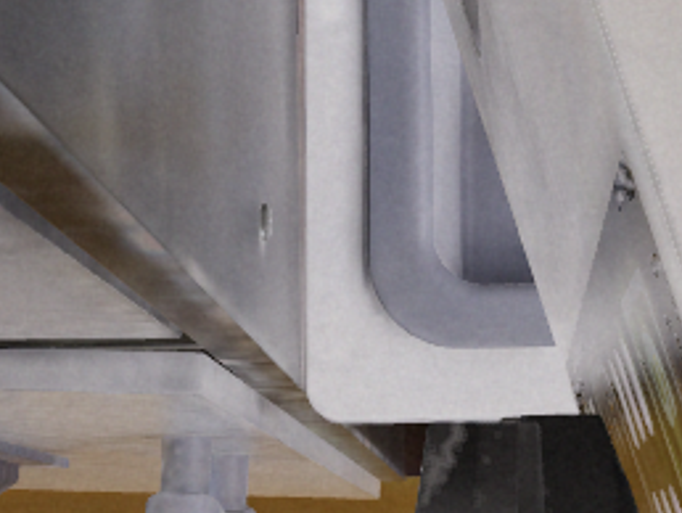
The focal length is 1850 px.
How far from the camera would you say pixel (x=469, y=149) is in centimeters? A rough figure will do.
=> 53
Tell me: pixel (x=223, y=482) or pixel (x=651, y=363), which is nearer the camera?
=> pixel (x=651, y=363)
If I'm looking through this camera, how far away is pixel (x=535, y=122) in centimeters? A rough figure will do.
=> 17
Pixel (x=48, y=236) and pixel (x=223, y=482): distance in centimeters? A rough figure will do.
=> 32
closer one? pixel (x=498, y=40) / pixel (x=48, y=236)
=> pixel (x=498, y=40)
Tell me the distance from the viewpoint to pixel (x=519, y=421). I need it in centimeters. A rough figure will do.
=> 11
